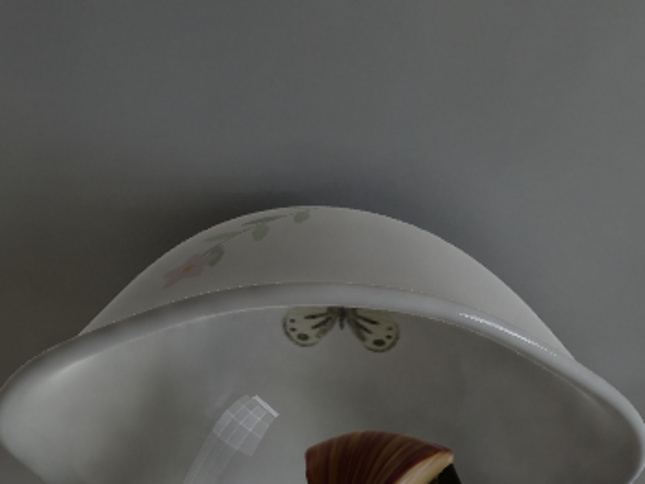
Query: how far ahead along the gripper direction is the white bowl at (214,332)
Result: 1.5 in.
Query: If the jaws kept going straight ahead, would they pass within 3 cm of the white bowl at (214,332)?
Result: No.
